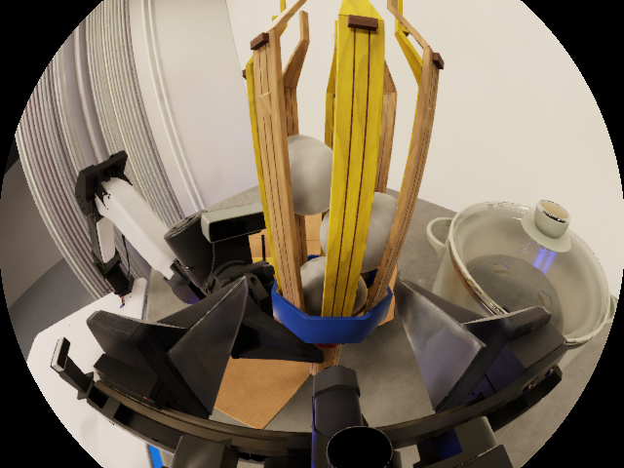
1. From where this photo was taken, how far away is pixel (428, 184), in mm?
Looks like 522 mm.
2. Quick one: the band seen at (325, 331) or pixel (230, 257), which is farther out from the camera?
Pixel (230, 257) is the more distant one.
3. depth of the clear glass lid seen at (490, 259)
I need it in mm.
The clear glass lid seen at (490, 259) sits about 145 mm away.
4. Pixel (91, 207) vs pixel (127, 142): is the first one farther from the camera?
nope
